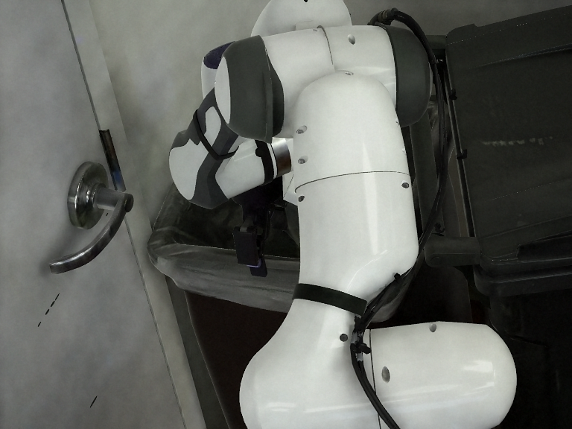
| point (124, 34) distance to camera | 2.38 metres. |
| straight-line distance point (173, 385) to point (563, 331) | 0.70 metres. |
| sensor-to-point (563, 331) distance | 2.26 metres. |
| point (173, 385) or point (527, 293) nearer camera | Point (527, 293). |
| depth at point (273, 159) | 2.14 metres. |
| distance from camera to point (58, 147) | 2.25 metres. |
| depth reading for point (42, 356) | 2.30 metres. |
